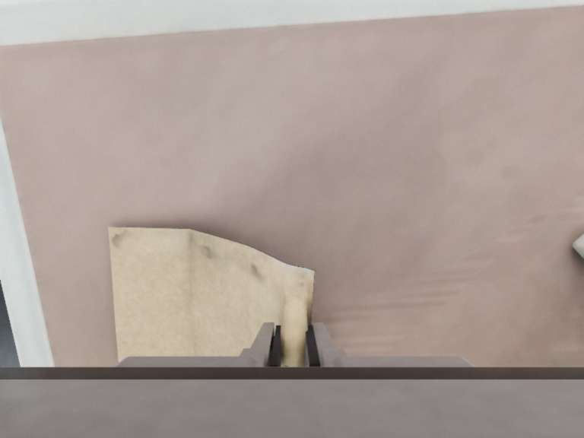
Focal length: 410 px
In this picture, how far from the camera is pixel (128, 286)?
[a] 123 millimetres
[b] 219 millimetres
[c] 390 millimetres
b
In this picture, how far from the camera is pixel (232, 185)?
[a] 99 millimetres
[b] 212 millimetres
b
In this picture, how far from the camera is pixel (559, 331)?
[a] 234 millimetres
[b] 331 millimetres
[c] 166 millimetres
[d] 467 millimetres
a
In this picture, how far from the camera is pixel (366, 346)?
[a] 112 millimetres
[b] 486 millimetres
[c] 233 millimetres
c
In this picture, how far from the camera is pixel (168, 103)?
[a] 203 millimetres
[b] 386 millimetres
a
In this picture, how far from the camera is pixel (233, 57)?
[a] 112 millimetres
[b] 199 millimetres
b
